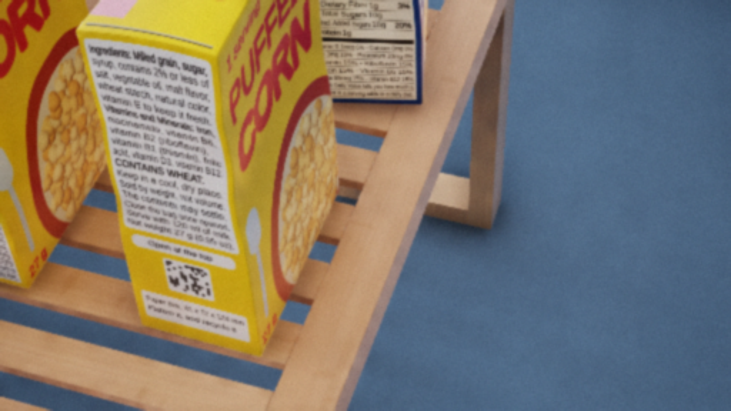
Say how much deeper the wooden slatted shelf at 480,27 sits than the surface at 122,394.
(1) 5.4 centimetres (2) 10.8 centimetres (3) 2.7 centimetres (4) 21.5 centimetres
Answer: 2
Compute the depth of the yellow cereal box at 243,180 in camera coordinates.
(1) 39.2 centimetres (2) 27.4 centimetres
Answer: 1
closer one? the surface at 721,56 / the surface at 530,353
(1) the surface at 530,353 (2) the surface at 721,56
Answer: 1
